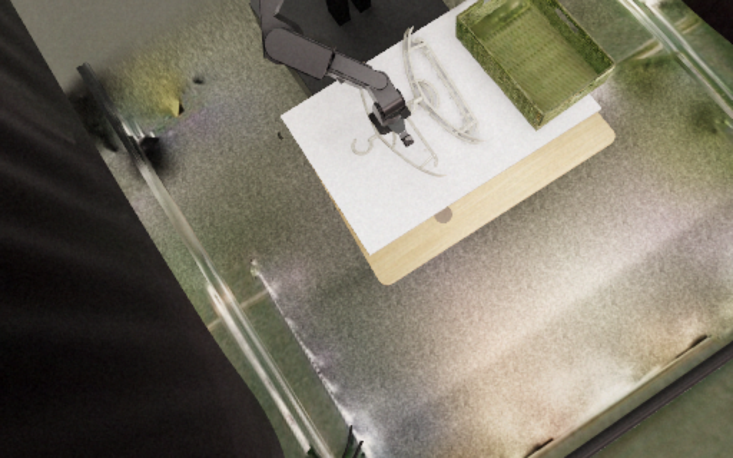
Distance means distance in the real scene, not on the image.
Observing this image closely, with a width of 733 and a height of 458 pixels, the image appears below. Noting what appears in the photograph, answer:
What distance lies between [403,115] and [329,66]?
25.4 cm

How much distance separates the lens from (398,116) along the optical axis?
1.67m

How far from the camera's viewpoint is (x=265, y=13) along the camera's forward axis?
1.53 metres

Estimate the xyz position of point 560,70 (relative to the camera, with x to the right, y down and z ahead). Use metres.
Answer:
(0.579, -0.472, 1.895)

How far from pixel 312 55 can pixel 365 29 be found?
0.90 m

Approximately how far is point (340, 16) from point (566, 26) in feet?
2.78

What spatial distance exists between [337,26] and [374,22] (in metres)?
0.14

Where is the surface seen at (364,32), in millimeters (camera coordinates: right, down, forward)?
(-8, -738, 2378)

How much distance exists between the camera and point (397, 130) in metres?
1.71

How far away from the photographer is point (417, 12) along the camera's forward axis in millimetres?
2381

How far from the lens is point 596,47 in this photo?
5.892ft

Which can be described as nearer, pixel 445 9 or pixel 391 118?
pixel 391 118

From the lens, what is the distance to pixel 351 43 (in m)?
2.37

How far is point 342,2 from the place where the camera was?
224.8 cm

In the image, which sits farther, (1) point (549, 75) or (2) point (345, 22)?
(2) point (345, 22)

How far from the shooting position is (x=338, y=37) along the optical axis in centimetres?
238.0

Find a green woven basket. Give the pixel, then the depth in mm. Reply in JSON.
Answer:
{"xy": [540, 80], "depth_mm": 1893}

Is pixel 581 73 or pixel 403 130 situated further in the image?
pixel 581 73
